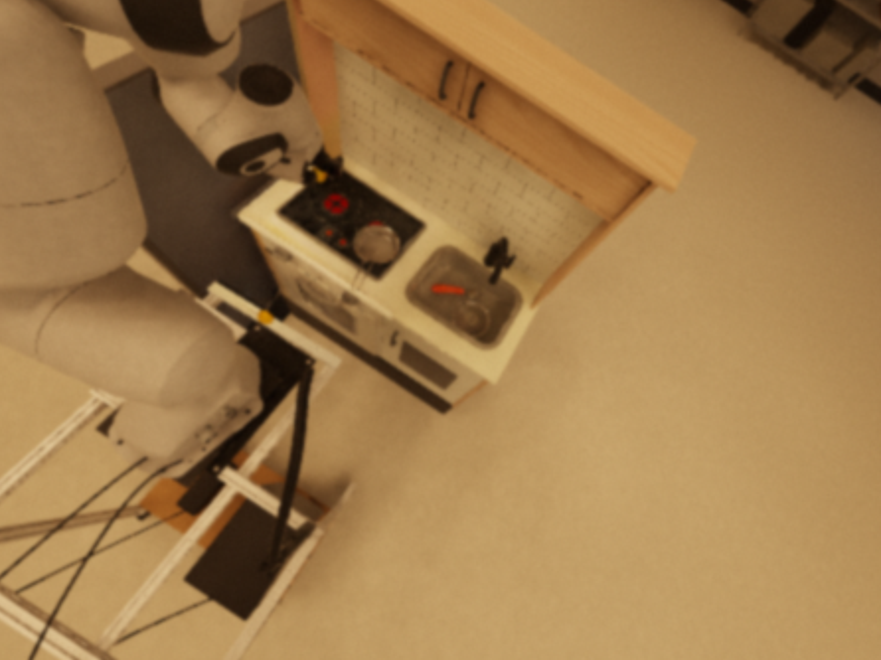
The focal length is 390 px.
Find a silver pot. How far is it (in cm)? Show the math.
Position in the image: (384, 242)
Edges: (357, 254), (398, 240)
Apparent size = sqrt((398 - 357)**2 + (254 - 240)**2) = 43 px
Real size ~ 9.5 cm
Distance from the camera = focal length * real size / apparent size = 390 * 9.5 / 43 = 86.2 cm
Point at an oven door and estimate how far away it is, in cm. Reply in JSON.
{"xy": [315, 293], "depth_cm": 95.9}
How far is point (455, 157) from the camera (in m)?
0.785
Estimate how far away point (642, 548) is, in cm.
142.9
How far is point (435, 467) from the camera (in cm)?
135.4
